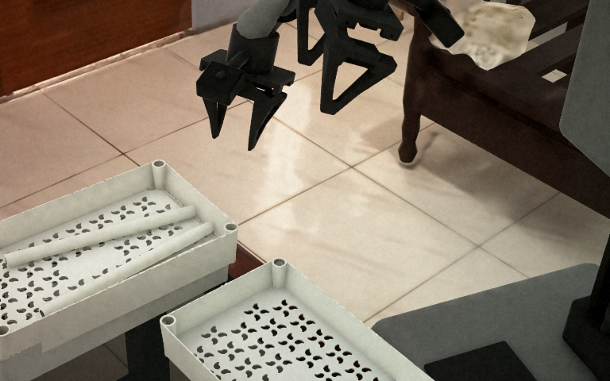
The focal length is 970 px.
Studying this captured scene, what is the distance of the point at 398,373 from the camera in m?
1.116

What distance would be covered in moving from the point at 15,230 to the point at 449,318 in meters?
0.720

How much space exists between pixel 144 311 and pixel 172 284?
0.156 ft

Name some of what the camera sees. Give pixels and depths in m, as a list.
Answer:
- white pole [103, 232]: 1.234 m
- white perforated tray [186, 325]: 1.164 m
- stacked white trays [23, 225]: 1.227 m

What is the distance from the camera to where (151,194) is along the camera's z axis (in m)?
1.326

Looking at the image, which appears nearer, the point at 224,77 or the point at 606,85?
the point at 224,77

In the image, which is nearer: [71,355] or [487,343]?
[71,355]

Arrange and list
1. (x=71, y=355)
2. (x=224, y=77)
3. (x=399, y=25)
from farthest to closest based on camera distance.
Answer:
(x=71, y=355) > (x=224, y=77) > (x=399, y=25)

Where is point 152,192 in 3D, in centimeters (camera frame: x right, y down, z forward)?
(-20.9, 0.3, 133.1)

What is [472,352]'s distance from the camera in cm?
151.5

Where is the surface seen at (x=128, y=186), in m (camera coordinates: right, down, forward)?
(-0.239, -0.005, 1.309)

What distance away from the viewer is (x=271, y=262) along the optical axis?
1221 mm

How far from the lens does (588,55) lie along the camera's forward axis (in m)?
1.174

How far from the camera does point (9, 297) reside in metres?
1.153

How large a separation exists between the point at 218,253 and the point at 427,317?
49.9cm

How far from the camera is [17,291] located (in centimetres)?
116.1

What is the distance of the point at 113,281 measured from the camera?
116.9cm

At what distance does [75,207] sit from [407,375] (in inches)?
19.18
